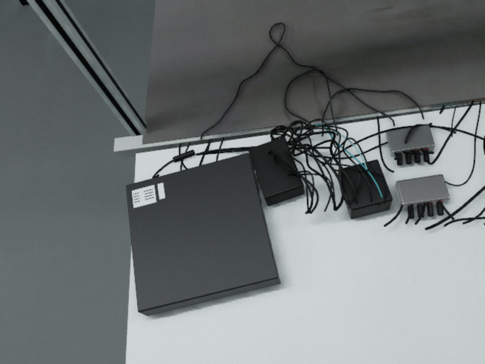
Let me know whether the computer exceeds 20 cm in width. Answer in JSON. -> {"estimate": true}
In this picture, how far from the camera is the hub at (418, 138) in centimeters? Answer in JSON. -> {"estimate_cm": 105.8}
Estimate depth: the computer. Use centimeters. Answer in JSON. -> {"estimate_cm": 100.5}
